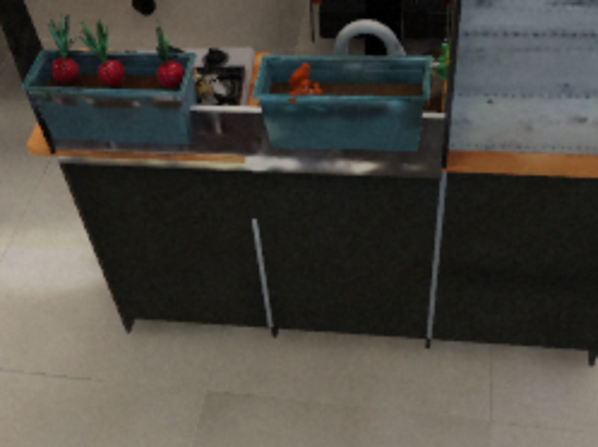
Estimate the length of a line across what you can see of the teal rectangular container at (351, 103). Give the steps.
True size ≈ 24.7 cm
Endpoints: (259, 103), (425, 103)
Size in the image = 425 − 259 = 166 px
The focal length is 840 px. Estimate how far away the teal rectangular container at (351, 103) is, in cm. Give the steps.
Distance from the camera = focal length × true size / size in the image = 840 × 24.7 / 166 = 125.0 cm
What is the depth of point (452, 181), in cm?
140.8
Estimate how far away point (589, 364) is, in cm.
176.9
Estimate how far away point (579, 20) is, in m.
1.163
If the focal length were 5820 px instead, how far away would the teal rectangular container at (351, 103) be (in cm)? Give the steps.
Distance from the camera = focal length × true size / size in the image = 5820 × 24.7 / 166 = 866.0 cm
